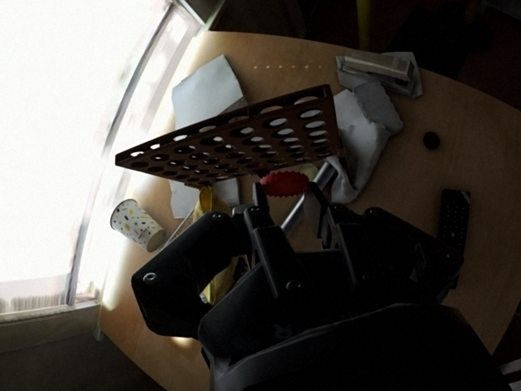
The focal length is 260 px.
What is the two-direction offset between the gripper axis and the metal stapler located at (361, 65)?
right 18.6 cm; up 11.6 cm
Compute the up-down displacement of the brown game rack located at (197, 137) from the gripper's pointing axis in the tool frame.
up 1.9 cm
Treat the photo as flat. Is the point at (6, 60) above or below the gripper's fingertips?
above
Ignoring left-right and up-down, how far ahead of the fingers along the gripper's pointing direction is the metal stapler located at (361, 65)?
about 28.9 cm
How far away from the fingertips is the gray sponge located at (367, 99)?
about 33.7 cm
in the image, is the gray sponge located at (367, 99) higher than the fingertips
yes
